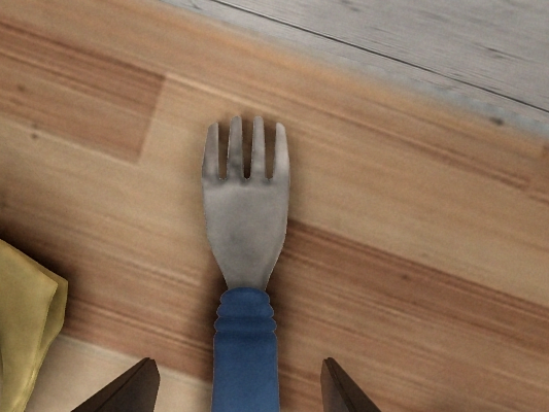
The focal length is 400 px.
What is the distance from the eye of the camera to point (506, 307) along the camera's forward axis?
133mm

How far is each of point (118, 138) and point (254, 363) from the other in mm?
82

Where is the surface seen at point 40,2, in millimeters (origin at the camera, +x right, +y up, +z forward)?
(-72, 63, 123)

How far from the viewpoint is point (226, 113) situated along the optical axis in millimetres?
127

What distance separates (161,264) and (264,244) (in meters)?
0.036

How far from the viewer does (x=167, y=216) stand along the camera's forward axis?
0.129 meters

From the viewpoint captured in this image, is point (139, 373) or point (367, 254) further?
point (367, 254)

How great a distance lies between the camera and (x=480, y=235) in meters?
0.131

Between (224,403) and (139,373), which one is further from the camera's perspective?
(224,403)

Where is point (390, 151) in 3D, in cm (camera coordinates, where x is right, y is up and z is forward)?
(3.7, 1.7, 12.8)

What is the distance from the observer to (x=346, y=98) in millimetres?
127

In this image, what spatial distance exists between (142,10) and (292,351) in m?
0.119

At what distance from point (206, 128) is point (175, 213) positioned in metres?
0.029

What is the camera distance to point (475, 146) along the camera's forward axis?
12.9cm

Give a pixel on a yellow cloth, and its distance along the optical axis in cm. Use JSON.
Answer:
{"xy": [28, 305], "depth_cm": 12.0}

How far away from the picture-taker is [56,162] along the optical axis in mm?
127

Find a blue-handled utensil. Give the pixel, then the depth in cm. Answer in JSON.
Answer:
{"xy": [246, 384], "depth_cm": 12.2}

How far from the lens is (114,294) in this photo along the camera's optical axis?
13.0 cm
